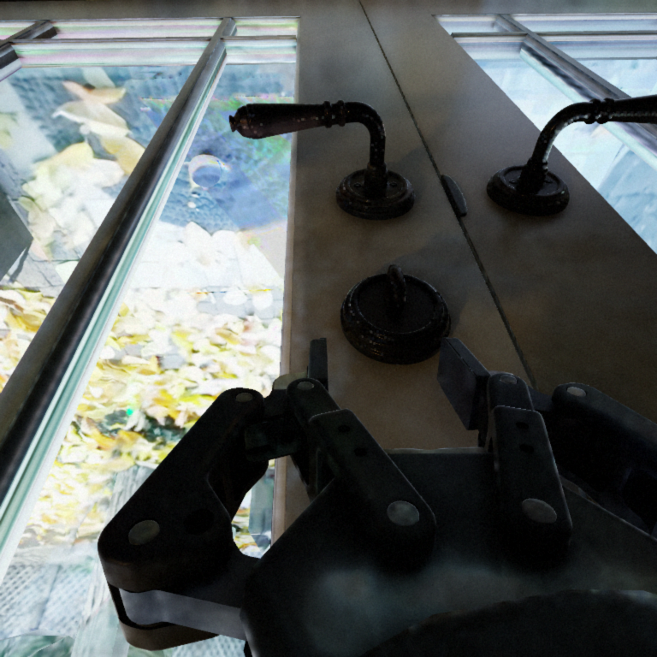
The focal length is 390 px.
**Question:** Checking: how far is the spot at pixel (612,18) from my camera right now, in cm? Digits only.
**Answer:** 79.6

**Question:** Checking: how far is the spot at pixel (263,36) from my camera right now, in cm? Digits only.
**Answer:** 67.7

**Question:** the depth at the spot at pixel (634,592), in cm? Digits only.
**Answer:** 4.2

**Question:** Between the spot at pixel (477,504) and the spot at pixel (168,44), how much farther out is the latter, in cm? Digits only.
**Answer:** 58.7

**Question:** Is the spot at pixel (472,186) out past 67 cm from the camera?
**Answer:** No

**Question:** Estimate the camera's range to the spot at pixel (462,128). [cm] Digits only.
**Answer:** 42.4

